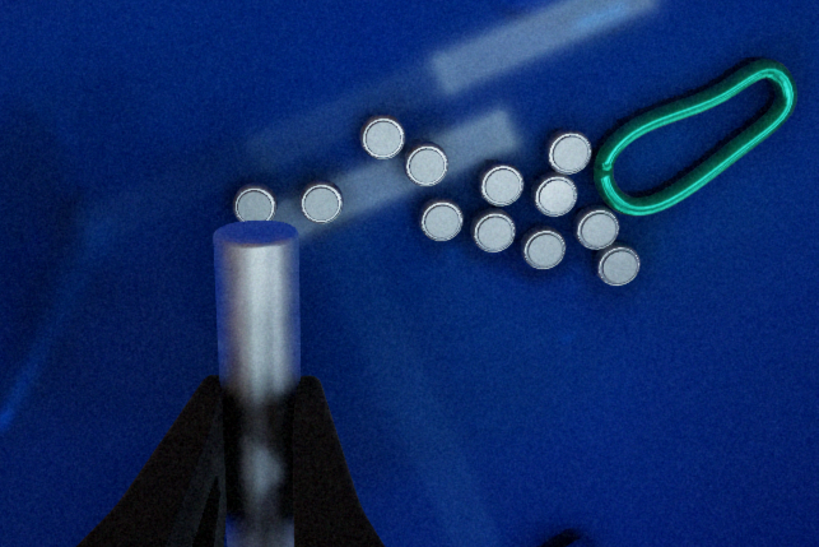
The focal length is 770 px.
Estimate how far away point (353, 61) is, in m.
0.160
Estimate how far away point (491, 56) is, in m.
0.159
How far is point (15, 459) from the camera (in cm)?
18.5
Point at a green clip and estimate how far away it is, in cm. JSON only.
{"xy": [721, 89], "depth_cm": 15.7}
